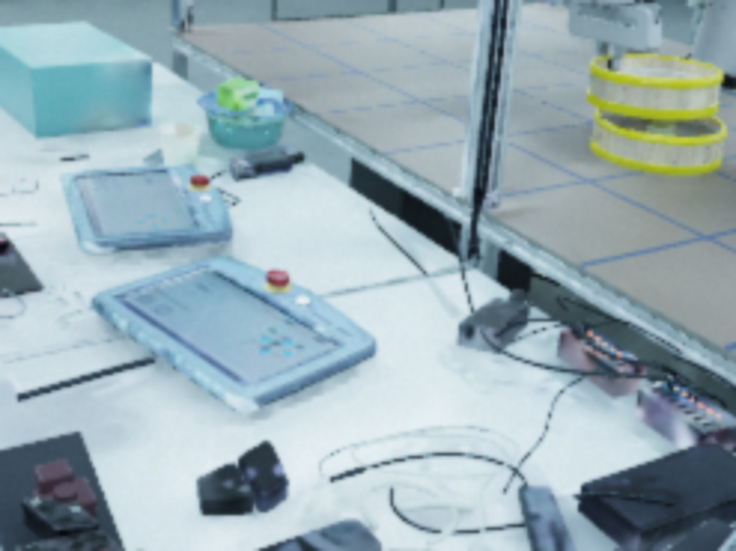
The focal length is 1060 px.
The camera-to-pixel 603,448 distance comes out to 1.18m.
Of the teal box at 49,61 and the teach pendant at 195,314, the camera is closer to the teach pendant.
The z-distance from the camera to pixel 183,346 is 1.24m.
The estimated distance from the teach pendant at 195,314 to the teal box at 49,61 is 0.84m.
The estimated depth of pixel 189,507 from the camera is 1.04m.
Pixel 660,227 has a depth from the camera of 1.56m.
